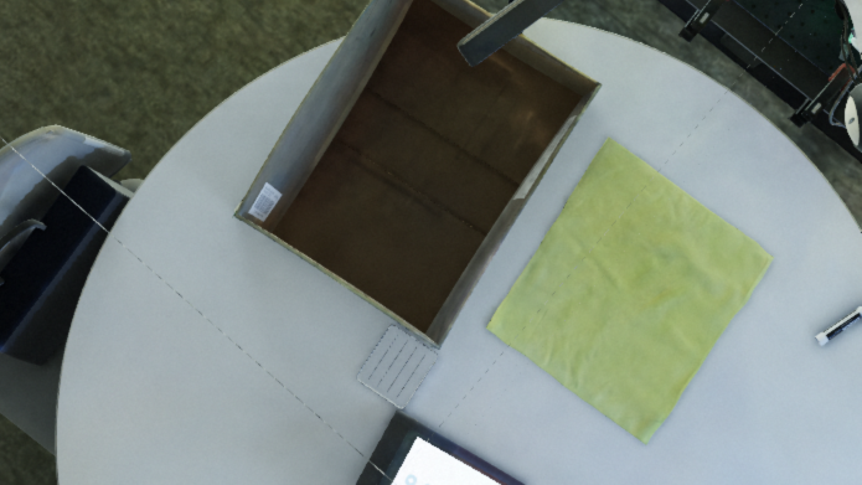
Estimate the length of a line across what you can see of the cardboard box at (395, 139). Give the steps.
Physical size ≈ 36.6 cm
Endpoints: (311, 86), (518, 216)
Apparent size = √((518 - 311)² + (216 - 86)²) = 244 px
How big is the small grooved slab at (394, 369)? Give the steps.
Physical size ≈ 10.5 cm
Endpoints: (378, 395), (415, 338)
Apparent size = √((415 - 378)² + (395 - 338)²) = 68 px
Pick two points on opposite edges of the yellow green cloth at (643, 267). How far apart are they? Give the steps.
Physical size ≈ 35.9 cm
Endpoints: (561, 385), (693, 198)
Apparent size = √((693 - 561)² + (385 - 198)²) = 229 px
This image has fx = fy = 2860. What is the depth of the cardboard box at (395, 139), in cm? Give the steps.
Depth = focal length · physical size / apparent size = 2860 · 36.6 / 244 = 429.0 cm
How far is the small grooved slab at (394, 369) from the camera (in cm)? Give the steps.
Depth = focal length · physical size / apparent size = 2860 · 10.5 / 68 = 441.6 cm
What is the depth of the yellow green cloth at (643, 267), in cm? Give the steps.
Depth = focal length · physical size / apparent size = 2860 · 35.9 / 229 = 448.4 cm
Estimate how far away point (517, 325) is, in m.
4.49
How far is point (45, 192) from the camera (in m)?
4.59
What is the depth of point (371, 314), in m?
4.50
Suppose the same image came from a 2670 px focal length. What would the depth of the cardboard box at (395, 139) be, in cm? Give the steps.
Depth = focal length · physical size / apparent size = 2670 · 36.6 / 244 = 400.5 cm
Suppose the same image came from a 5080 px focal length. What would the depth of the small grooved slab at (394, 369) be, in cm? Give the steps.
Depth = focal length · physical size / apparent size = 5080 · 10.5 / 68 = 784.4 cm
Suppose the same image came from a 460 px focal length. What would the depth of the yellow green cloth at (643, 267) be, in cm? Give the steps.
Depth = focal length · physical size / apparent size = 460 · 35.9 / 229 = 72.1 cm
